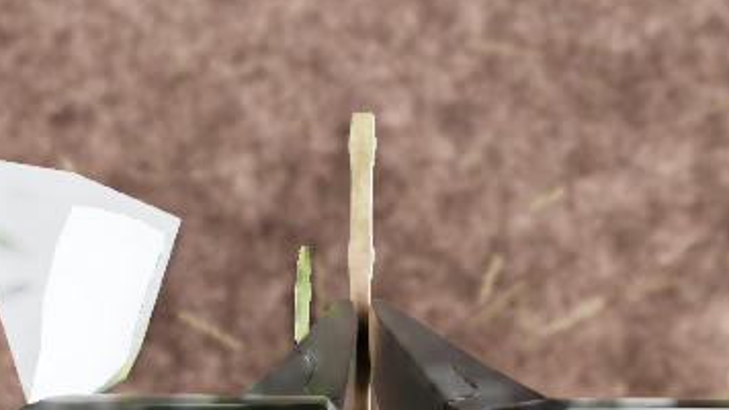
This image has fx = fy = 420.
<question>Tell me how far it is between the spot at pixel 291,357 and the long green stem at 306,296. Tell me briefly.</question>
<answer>The distance is about 11.0 cm.</answer>
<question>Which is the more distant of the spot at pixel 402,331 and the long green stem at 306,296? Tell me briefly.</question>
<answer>I'd go with the long green stem at 306,296.</answer>
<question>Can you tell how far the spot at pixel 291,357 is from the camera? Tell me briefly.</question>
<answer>About 6.7 cm from the camera.</answer>
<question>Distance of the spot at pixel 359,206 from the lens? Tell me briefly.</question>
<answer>About 10.7 cm from the camera.</answer>
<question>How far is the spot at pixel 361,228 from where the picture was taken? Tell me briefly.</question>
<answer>The camera is 10.7 cm from the spot at pixel 361,228.</answer>
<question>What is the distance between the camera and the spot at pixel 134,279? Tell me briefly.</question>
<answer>That's 16.8 cm.</answer>
